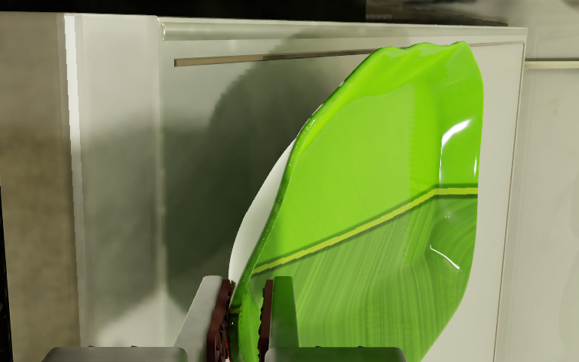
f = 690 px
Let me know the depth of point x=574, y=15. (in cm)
67.3 cm
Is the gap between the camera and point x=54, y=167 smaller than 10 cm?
no
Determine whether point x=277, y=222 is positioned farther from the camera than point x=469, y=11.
no
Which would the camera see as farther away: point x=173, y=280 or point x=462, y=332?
point x=462, y=332
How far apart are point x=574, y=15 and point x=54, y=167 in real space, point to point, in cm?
61.4 cm
